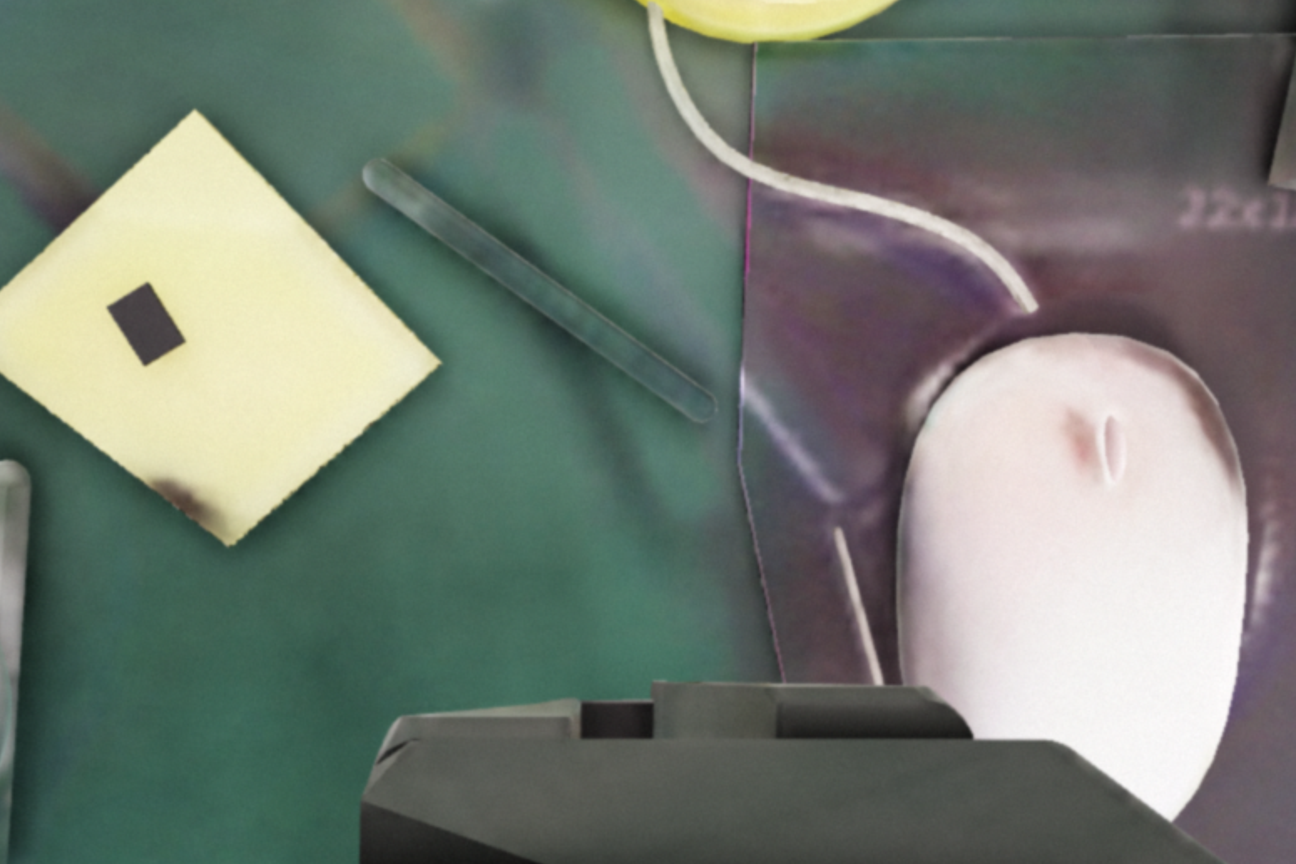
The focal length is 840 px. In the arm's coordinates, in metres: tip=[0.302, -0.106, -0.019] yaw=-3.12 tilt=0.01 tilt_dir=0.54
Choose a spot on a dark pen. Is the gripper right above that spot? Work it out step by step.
Dark pen: pixel (500, 256)
Where the gripper would land: (600, 647)
Error right in the image ~ -0.022 m
Error up in the image ~ 0.090 m
Image right, in the arm's axes = (cos(yaw), sin(yaw)) = (cos(-3.12), sin(-3.12)) = (-1.000, -0.022)
Image up, in the arm's axes = (-sin(yaw), cos(yaw)) = (0.022, -1.000)
Move = error right * image right + error up * image up = -0.022 * (-1.000, -0.022) + 0.090 * (0.022, -1.000) = (0.024, -0.090) m
Target = tip + move = (0.302, -0.106) + (0.024, -0.090) = (0.326, -0.196) m
Length of the move = sqrt(0.024**2 + (-0.090)**2) = 0.093 m
Lined up (within 0.02 m)? 0.093 >= 0.02, so no
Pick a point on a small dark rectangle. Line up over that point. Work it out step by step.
Small dark rectangle: pixel (151, 338)
Where the gripper would land: (600, 647)
Error right in the image ~ -0.099 m
Error up in the image ~ 0.073 m
Image right, in the arm's axes = (cos(yaw), sin(yaw)) = (cos(-3.12), sin(-3.12)) = (-1.000, -0.022)
Image up, in the arm's axes = (-sin(yaw), cos(yaw)) = (0.022, -1.000)
Move = error right * image right + error up * image up = -0.099 * (-1.000, -0.022) + 0.073 * (0.022, -1.000) = (0.101, -0.071) m
Target = tip + move = (0.302, -0.106) + (0.101, -0.071) = (0.403, -0.177) m
Length of the move = sqrt(0.101**2 + (-0.071)**2) = 0.123 m
Lined up to begin with (within 0.02 m)? 0.123 >= 0.02, so no
